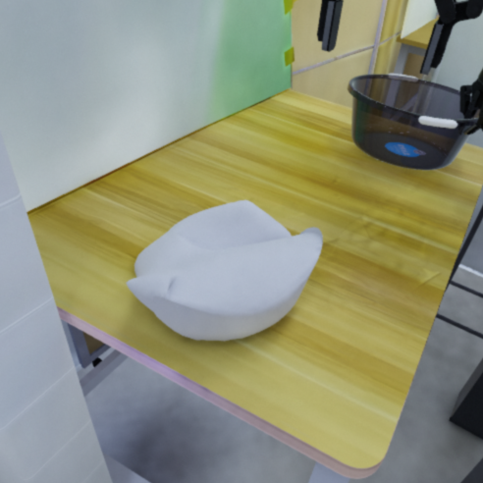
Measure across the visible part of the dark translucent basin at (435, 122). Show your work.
True size ≈ 30.7 cm
Edge pixels: (352, 106), (468, 139)
Size in pixels = √((468 - 352)² + (139 - 106)²) = 121 px
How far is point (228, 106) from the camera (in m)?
1.234
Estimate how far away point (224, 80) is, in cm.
118.7
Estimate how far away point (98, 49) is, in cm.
81.1
